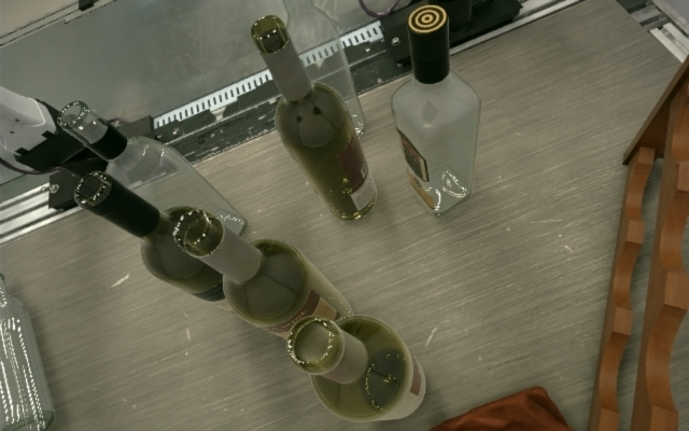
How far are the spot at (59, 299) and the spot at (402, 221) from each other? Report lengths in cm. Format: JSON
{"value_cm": 52.2}
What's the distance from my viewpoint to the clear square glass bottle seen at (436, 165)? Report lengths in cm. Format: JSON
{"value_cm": 41.4}
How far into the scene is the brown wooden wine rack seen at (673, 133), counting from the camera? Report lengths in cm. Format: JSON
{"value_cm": 37.2}
